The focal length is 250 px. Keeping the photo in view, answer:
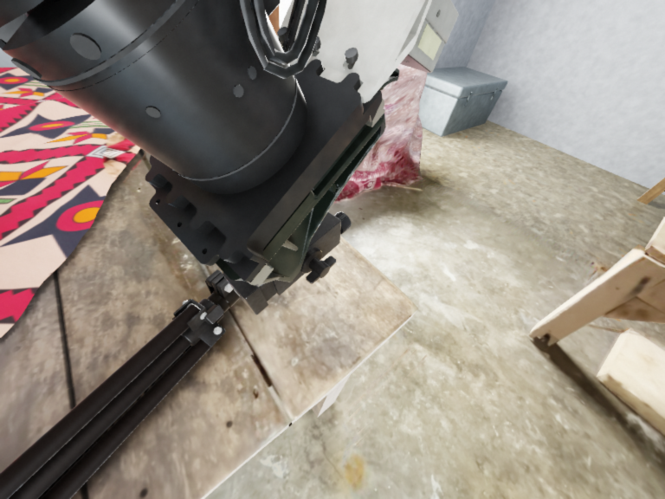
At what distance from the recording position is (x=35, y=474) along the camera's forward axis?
166 mm

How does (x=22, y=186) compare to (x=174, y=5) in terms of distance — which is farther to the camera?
(x=22, y=186)

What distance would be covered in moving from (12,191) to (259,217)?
53.1 centimetres

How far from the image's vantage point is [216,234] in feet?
0.314

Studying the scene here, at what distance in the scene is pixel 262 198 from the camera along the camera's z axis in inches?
3.43

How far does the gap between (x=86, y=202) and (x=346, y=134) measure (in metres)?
0.461

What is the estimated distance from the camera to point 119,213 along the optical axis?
38.0cm

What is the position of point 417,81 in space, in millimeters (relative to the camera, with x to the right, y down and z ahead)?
(372, -734, 1073)

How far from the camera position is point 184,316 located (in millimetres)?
232

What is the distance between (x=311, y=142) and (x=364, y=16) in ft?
0.175

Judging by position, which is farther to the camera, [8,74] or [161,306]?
[8,74]

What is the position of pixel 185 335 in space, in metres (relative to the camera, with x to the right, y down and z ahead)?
(-0.140, 0.082, 0.236)

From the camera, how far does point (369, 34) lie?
9.2 centimetres

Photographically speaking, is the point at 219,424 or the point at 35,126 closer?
the point at 219,424

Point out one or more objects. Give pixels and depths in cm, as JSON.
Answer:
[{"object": "small black wing screw", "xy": [318, 273], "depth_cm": 18.5}, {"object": "black tripod", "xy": [155, 359], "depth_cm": 22.0}]

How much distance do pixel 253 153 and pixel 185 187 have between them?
42mm

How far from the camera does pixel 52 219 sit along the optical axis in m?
0.340

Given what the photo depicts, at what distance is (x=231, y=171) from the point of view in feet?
0.263
